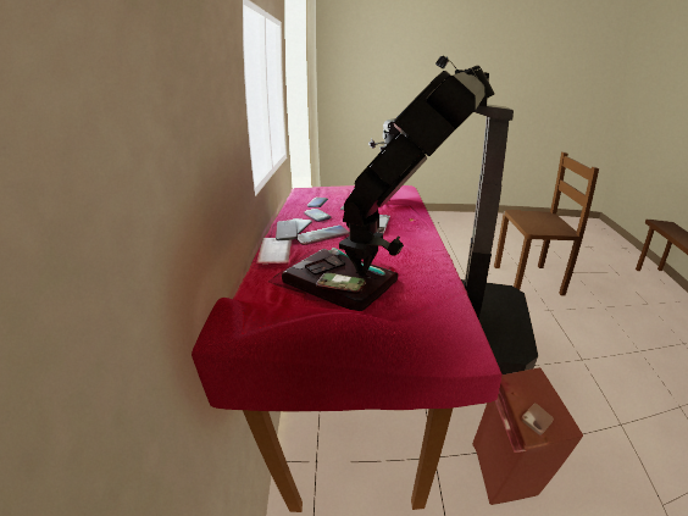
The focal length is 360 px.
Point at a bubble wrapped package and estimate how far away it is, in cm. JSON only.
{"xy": [271, 247], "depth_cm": 106.2}
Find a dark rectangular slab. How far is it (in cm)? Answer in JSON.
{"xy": [342, 299], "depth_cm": 81.8}
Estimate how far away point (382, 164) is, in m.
0.718
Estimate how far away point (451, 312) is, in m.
0.819
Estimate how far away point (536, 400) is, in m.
1.000
